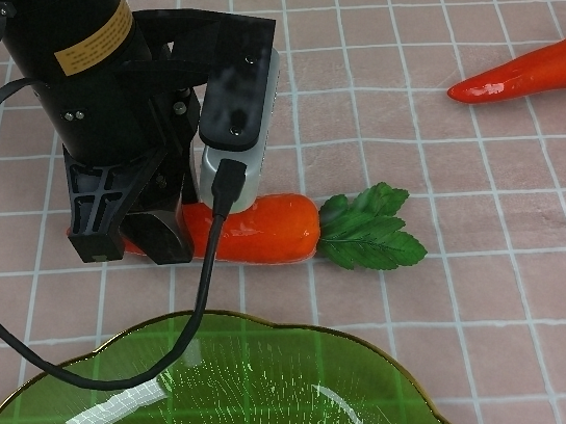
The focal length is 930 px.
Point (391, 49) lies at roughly 663 mm from the camera.
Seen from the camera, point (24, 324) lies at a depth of 509 mm.
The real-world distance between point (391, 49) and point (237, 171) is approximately 318 mm.
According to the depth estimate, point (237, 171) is 376 mm from the camera.
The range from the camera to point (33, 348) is 499 mm.
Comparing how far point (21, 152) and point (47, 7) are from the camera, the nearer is point (47, 7).
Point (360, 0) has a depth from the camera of 704 mm.
